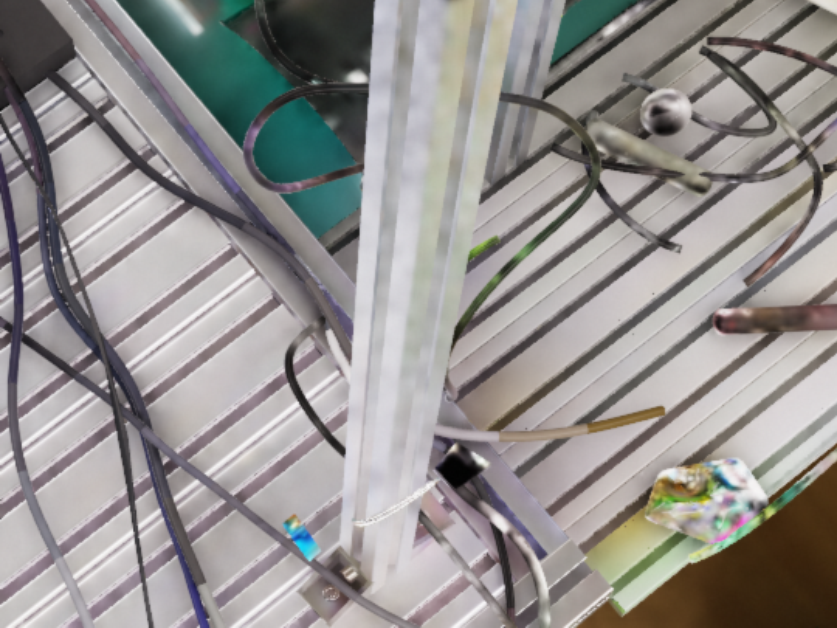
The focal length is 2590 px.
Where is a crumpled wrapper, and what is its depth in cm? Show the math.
Location: (738, 500)
Edges: (657, 476), (757, 514)
Size in pixels = √((757 − 657)² + (514 − 476)²) = 107 px
Physical size ≈ 6.4 cm
Distance from the camera = focal length × physical size / size in pixels = 2590 × 6.4 / 107 = 154.9 cm
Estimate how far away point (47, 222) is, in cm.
154.3
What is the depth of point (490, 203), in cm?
160.2
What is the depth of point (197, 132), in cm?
155.7
